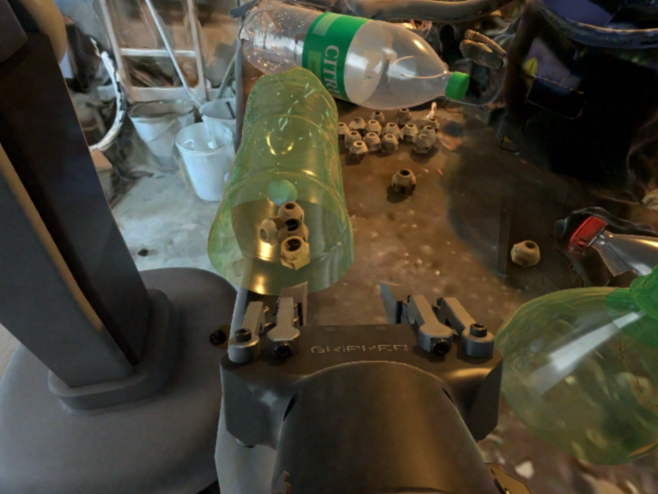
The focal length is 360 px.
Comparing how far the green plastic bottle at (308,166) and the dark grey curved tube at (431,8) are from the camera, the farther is the dark grey curved tube.
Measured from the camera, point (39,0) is 41 centimetres away.
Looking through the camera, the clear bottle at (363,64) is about 44 centimetres away.
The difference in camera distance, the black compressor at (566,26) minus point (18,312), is -16 centimetres.
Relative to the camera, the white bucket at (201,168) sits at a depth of 144 centimetres.
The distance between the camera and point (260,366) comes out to 11 centimetres.
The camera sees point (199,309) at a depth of 88 centimetres.
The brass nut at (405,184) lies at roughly 38 centimetres from the camera.
